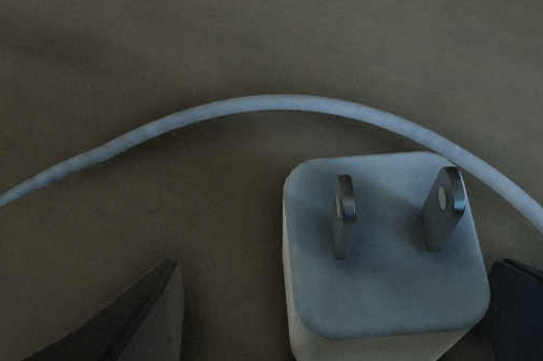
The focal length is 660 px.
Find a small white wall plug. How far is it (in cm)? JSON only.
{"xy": [357, 283], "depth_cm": 8.7}
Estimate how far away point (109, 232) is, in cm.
12.2
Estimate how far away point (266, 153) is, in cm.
12.9
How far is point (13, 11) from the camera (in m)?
0.150
